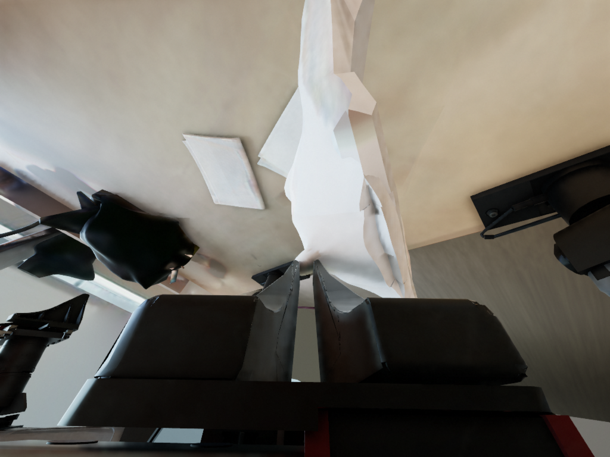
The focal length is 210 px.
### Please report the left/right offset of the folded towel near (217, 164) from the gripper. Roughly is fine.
Left 18 centimeters

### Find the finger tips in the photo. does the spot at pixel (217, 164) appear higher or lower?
Higher

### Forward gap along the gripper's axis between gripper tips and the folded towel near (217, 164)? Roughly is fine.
Approximately 28 centimeters

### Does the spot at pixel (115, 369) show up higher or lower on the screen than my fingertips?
Lower

